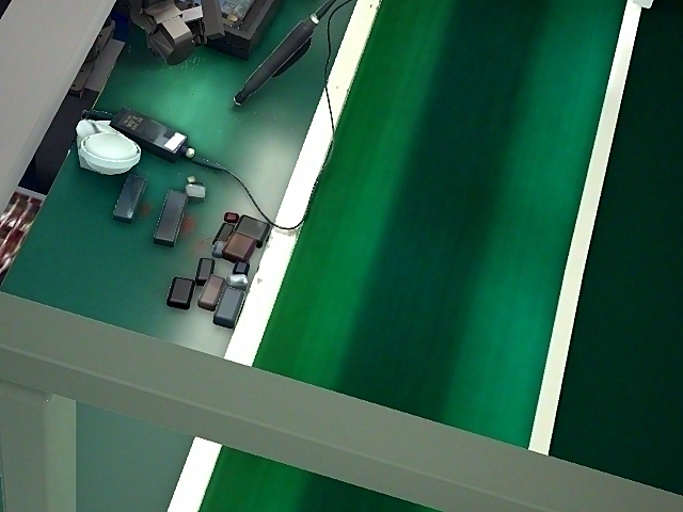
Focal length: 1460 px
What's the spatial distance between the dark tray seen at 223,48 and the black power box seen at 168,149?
approx. 0.30m
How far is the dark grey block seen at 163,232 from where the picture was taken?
approx. 2.53m
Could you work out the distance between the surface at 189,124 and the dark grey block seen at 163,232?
approx. 0.27m
